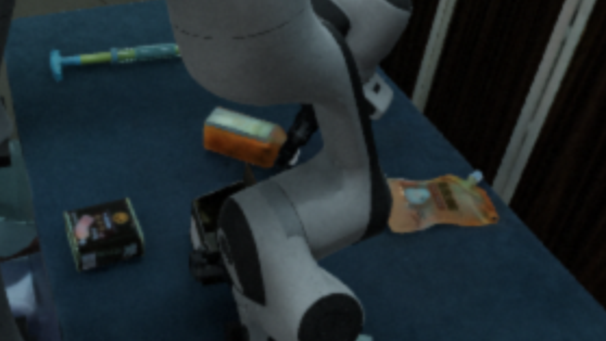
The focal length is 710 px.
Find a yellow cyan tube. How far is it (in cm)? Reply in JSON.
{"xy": [59, 59], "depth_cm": 137.6}
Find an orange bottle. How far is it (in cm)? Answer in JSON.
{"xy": [237, 135], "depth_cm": 116.3}
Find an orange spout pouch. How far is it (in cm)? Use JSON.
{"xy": [468, 205], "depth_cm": 111.1}
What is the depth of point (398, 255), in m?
1.047
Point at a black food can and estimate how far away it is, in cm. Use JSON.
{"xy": [107, 242], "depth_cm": 98.1}
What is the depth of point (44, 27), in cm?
151.3
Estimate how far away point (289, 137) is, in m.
1.065
